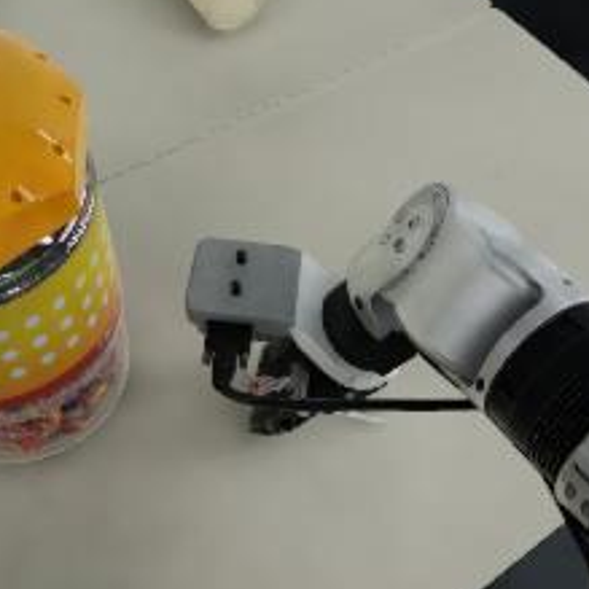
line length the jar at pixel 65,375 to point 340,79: 0.400m
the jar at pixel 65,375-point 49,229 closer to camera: point 49,229
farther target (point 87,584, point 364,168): point 364,168
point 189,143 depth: 0.632m
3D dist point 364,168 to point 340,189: 0.032m
